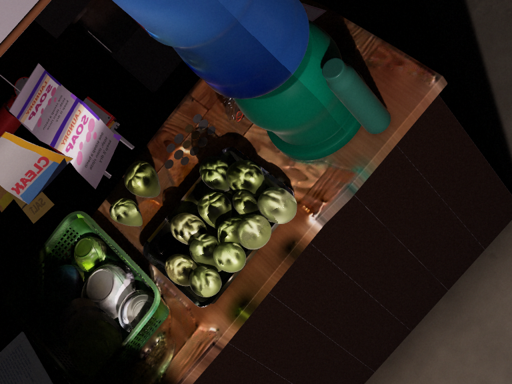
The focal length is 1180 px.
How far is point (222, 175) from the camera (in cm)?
266.8
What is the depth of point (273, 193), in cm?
257.8
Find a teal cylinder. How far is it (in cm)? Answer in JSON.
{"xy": [356, 97], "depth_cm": 251.1}
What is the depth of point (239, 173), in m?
2.638
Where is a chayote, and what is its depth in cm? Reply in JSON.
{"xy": [215, 209], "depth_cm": 263.8}
